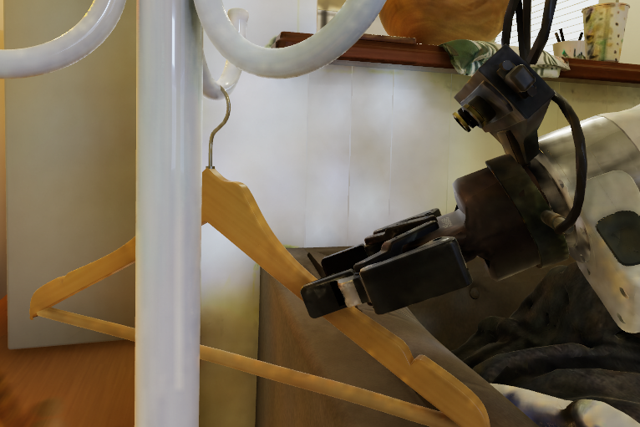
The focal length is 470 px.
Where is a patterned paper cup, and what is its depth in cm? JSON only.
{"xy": [606, 29], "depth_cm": 94.4}
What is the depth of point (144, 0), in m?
0.267
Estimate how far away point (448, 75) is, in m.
0.914
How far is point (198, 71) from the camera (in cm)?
28.0
